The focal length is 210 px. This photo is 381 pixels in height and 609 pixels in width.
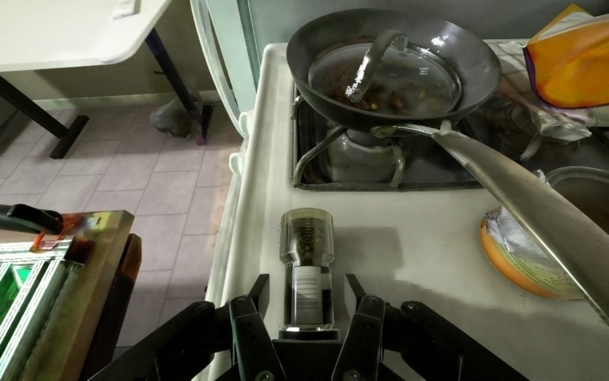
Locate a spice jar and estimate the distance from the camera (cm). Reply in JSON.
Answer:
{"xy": [301, 308], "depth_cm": 13.7}

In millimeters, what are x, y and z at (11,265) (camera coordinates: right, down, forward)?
(-447, 114, 325)

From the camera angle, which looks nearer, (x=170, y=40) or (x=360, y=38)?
(x=360, y=38)

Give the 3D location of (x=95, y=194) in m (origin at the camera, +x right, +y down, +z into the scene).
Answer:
(-1.264, 0.027, 1.290)

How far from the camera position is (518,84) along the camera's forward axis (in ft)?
0.791

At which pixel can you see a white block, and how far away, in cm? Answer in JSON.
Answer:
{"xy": [126, 7], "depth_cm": 87.3}

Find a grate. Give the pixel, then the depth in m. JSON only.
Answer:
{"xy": [401, 165], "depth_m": 0.201}

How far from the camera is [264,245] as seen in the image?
0.196m

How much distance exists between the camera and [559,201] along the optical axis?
9.2 centimetres

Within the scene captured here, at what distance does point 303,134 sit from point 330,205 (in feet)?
0.338

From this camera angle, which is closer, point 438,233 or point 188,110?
point 438,233

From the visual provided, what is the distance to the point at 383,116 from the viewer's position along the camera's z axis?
0.538ft

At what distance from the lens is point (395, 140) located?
0.694 feet

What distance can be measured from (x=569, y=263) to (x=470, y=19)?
0.473 meters

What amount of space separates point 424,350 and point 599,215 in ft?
0.645

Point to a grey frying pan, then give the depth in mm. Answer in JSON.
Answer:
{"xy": [448, 40], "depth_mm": 250}

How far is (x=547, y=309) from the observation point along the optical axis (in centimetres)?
16.8

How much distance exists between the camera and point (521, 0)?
34.7 cm

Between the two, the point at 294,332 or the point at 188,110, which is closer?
the point at 294,332

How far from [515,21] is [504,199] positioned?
19.27 inches

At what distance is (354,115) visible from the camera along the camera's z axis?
0.570ft
